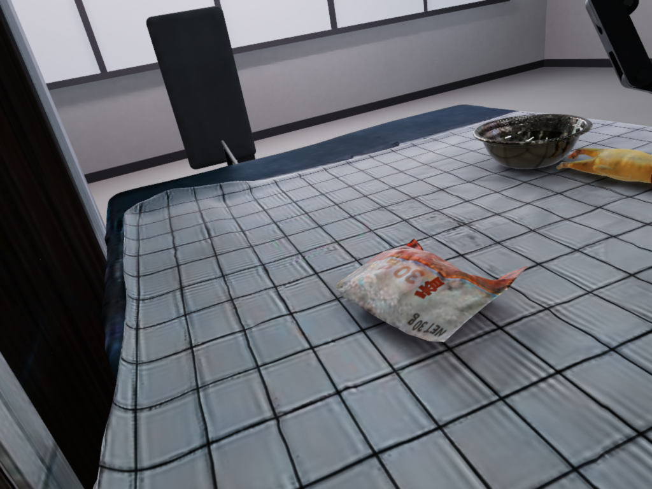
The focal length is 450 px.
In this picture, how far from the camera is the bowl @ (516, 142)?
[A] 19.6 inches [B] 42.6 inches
[A]
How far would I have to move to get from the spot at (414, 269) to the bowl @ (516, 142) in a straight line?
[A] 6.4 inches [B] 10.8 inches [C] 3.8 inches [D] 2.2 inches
[B]
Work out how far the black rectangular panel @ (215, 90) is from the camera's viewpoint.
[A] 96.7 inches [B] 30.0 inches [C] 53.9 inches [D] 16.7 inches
[C]
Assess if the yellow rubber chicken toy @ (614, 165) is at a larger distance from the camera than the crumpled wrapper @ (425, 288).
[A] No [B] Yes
[B]
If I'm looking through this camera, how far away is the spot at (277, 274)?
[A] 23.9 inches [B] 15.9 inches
[B]
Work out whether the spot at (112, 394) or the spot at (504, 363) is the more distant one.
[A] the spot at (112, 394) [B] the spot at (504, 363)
[A]
